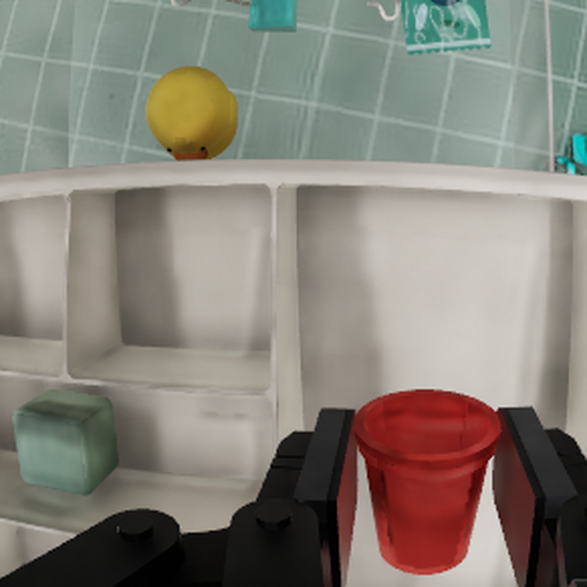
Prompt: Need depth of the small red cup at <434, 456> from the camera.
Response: around 106 mm

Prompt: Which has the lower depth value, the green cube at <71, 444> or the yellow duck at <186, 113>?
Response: the green cube

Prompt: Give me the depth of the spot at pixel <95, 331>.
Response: around 180 mm

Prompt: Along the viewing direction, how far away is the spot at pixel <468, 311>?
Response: around 177 mm

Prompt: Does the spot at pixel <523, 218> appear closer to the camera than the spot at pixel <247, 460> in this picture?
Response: yes

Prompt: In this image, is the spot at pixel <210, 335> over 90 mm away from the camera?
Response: yes

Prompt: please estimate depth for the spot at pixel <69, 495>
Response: around 184 mm

